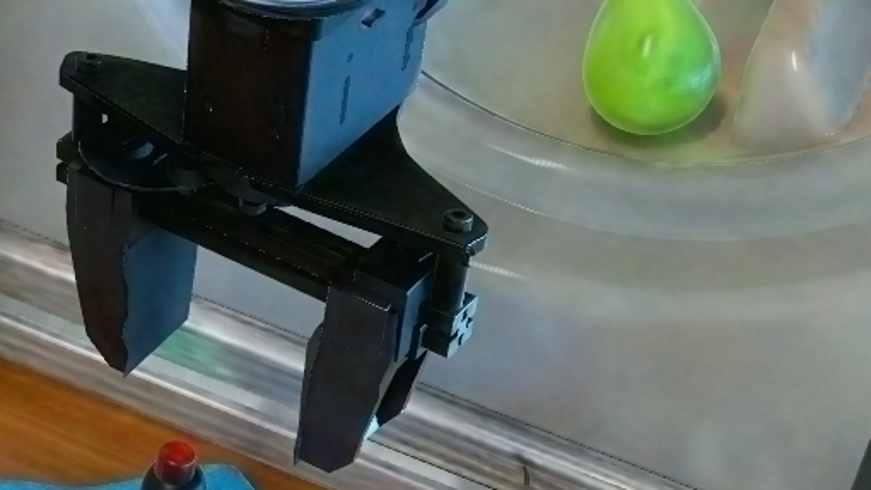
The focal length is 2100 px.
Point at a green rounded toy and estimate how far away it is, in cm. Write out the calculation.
Position in the image: (675, 70)
Opposite edges: (582, 67), (720, 67)
Apparent span = 720 - 582 = 138 px
True span ≈ 3.5 cm
Distance from the camera = focal length · true span / apparent span = 2100 · 3.5 / 138 = 53.3 cm
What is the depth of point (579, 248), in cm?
54.0
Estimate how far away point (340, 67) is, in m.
0.409
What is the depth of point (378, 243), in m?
0.433
